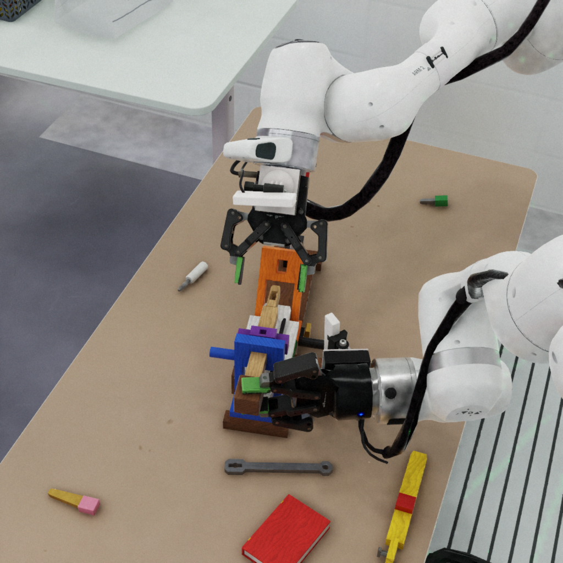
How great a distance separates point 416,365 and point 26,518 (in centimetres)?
56.3

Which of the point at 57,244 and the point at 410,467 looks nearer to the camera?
the point at 410,467

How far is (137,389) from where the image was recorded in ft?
4.802

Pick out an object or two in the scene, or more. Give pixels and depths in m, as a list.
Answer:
- pink-headed peg (89, 503): 1.301 m
- link (237, 462): 1.362 m
- book (288, 544): 1.259 m

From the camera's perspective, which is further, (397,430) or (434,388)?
(397,430)

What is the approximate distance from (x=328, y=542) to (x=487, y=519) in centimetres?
31.6

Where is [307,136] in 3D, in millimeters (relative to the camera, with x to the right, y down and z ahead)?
(35, -197, 1310)

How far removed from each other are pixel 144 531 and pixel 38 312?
1.647m

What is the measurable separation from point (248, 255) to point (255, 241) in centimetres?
34.9

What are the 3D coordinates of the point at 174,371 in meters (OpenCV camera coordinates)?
(-0.167, 0.140, 1.492)

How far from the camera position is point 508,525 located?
146.5 centimetres

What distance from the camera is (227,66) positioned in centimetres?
213.2

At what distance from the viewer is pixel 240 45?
219.7 cm

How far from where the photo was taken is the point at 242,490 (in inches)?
52.71

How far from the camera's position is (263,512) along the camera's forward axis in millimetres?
1314

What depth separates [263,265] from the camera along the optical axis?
4.846ft

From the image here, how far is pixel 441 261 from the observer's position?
66.65 inches

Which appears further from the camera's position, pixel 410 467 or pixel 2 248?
pixel 2 248
